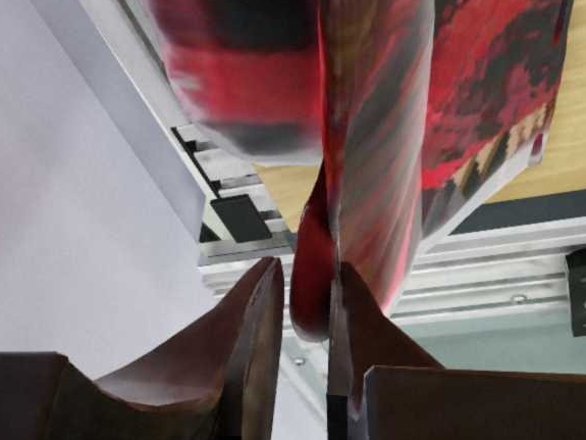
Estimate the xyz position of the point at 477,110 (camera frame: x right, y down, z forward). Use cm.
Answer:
(6.3, -3.7, 22.1)

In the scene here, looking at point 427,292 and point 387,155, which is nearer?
point 387,155

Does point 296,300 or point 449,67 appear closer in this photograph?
point 296,300

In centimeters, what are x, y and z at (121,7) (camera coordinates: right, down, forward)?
(-6.8, -8.5, 26.3)

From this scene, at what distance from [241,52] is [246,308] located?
151 millimetres

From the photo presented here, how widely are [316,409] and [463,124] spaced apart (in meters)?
0.355

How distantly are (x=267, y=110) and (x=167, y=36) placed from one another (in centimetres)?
4.9

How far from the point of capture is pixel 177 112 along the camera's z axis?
0.305 meters

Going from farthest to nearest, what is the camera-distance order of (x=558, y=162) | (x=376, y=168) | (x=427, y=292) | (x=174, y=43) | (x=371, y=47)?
(x=427, y=292) > (x=558, y=162) > (x=174, y=43) > (x=376, y=168) > (x=371, y=47)

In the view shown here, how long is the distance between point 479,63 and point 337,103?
0.112 m

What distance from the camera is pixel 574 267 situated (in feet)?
1.071

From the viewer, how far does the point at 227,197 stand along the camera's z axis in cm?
35.0

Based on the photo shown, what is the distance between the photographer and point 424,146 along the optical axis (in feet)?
0.707

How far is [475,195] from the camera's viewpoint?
26.6 cm

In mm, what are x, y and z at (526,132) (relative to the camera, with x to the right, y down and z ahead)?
(91, -34, 252)

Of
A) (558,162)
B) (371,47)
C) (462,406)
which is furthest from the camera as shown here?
(558,162)

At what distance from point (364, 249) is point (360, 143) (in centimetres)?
4.4

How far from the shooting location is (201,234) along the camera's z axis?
57.67 inches

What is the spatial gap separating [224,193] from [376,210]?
0.606 ft

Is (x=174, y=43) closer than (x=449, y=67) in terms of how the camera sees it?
No

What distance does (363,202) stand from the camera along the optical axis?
0.536 ft

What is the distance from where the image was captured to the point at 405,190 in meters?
0.199

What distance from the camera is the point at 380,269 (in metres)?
0.193
